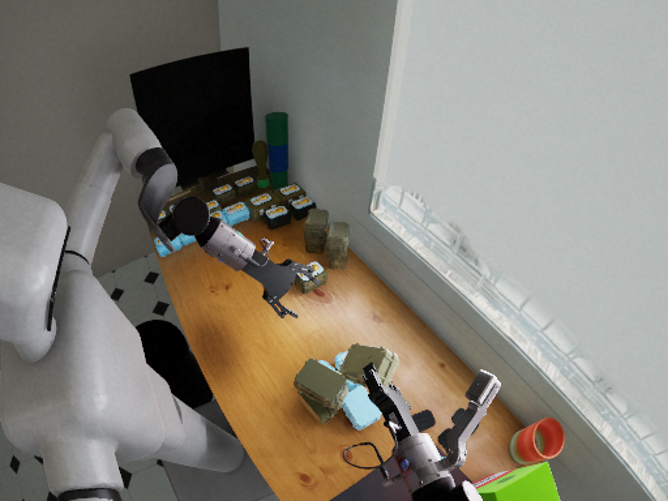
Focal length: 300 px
How do the orange mug at (544, 432) and the spot at (88, 215) compare, which is closer to the camera? Tell me briefly.

The spot at (88, 215) is nearer.

Camera-to-spot at (179, 362) range? Tell me briefly.

The camera is 102.4cm from the spot at (179, 362).

the depth at the blue case at (235, 215)? Tell me briefly.

Its depth is about 109.7cm.

Length of the straight line joining the blue case at (235, 215) and the orange mug at (544, 432)? Tell me briefly.

Looks like 125.6cm.

what is distance of the spot at (39, 346) to the camera
Tell me briefly.

Somewhere near 20.8cm.

